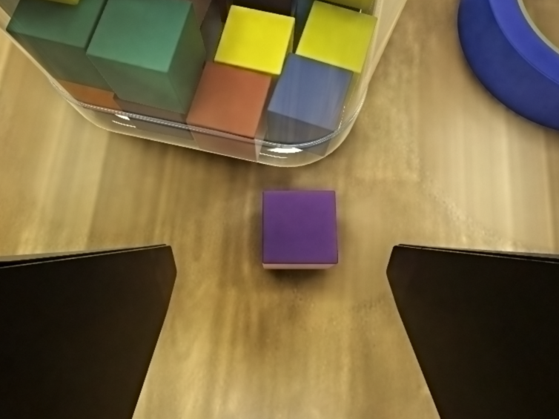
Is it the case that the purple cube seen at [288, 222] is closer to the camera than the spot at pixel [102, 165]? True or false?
true
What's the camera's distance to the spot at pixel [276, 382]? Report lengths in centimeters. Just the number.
13.8
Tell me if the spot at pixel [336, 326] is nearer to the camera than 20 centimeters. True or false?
true
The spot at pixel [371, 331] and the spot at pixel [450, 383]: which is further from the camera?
spot at pixel [371, 331]
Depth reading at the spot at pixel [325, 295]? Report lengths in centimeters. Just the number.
14.5
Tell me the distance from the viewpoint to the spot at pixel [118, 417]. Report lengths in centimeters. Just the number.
7.1
